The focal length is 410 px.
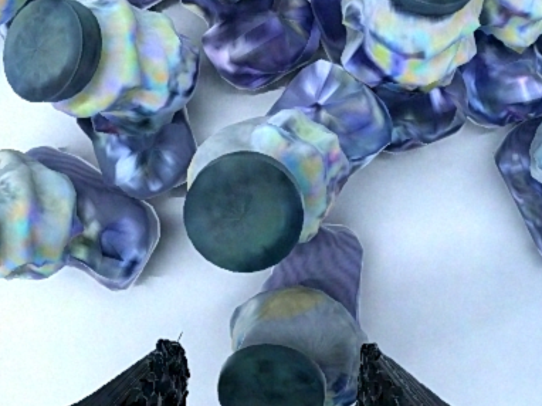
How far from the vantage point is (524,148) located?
0.133 meters

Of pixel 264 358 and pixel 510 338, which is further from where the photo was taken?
pixel 510 338

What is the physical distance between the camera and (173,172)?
0.134m

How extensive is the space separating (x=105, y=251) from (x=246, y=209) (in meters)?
0.063

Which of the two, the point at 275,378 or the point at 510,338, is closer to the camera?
the point at 275,378

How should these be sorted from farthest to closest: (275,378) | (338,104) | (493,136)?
(493,136)
(338,104)
(275,378)

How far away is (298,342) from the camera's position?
0.101m

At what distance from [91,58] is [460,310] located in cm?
16.4

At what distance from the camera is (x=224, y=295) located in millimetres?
161

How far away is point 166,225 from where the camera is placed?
0.520 feet

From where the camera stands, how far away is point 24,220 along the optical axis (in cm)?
10.5

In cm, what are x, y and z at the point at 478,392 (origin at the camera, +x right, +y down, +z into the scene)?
(10.0, 8.8, 16.3)

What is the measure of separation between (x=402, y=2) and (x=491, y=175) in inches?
3.69

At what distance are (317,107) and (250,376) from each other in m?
0.083

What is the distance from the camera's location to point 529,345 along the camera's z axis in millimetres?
160

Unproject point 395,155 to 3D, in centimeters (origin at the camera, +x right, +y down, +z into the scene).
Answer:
(4.8, -1.9, 15.3)

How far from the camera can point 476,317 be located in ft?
0.521
